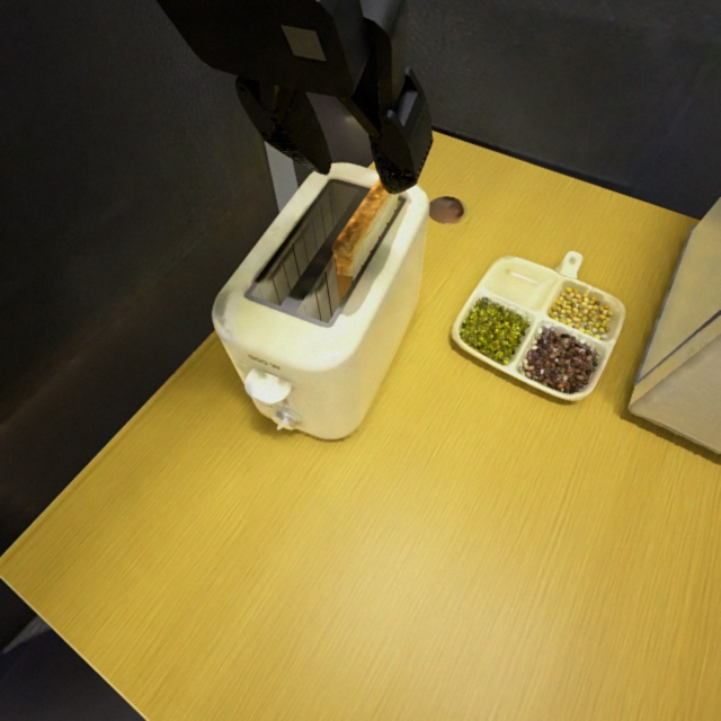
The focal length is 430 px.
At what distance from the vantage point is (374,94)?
0.21 metres

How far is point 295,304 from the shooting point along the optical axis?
13.56 inches

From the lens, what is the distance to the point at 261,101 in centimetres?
23.5

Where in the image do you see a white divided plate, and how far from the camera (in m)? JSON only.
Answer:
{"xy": [531, 282], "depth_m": 0.555}

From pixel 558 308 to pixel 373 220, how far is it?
293mm

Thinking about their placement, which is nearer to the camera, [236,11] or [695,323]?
[236,11]

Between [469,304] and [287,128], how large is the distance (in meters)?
0.33

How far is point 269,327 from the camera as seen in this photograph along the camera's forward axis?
0.33 m

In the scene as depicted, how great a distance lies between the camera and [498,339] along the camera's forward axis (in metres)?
0.50

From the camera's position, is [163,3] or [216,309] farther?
[216,309]

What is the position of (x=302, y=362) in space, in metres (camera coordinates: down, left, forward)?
(0.001, 0.043, 0.317)

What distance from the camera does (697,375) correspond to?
14.22 inches

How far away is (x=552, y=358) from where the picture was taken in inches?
19.06

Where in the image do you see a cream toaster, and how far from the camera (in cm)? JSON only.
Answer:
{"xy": [291, 311], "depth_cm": 34.1}

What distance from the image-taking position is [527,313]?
20.25 inches

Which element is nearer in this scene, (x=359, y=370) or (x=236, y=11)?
(x=236, y=11)

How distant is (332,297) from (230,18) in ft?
0.85

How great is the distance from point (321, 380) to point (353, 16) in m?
0.23

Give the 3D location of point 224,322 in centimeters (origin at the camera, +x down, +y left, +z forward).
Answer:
(-2.9, 10.6, 33.5)
